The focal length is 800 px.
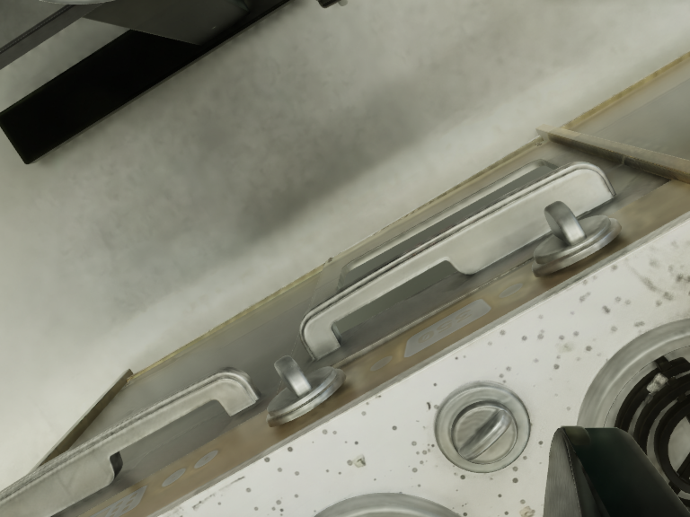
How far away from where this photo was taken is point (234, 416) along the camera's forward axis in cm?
59.8

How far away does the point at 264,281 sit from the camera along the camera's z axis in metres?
1.024

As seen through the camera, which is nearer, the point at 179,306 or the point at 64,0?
the point at 64,0

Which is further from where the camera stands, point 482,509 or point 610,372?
point 482,509

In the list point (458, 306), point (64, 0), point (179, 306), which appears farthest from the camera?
point (179, 306)

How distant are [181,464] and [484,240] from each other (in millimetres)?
260

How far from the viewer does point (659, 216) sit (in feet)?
1.499

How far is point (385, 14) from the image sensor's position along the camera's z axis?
0.947 m

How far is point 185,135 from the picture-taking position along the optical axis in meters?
0.990

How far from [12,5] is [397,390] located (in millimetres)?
274

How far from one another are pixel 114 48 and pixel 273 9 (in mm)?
192

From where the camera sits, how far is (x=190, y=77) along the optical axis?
97.5 centimetres

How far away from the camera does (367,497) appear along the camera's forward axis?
456 mm

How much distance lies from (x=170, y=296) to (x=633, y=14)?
2.182ft

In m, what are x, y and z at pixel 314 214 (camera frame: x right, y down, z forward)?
(-0.039, -0.055, 1.002)

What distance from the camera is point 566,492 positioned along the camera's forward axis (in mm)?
64

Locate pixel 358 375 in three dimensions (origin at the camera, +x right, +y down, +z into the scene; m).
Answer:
(0.009, 0.074, 0.506)
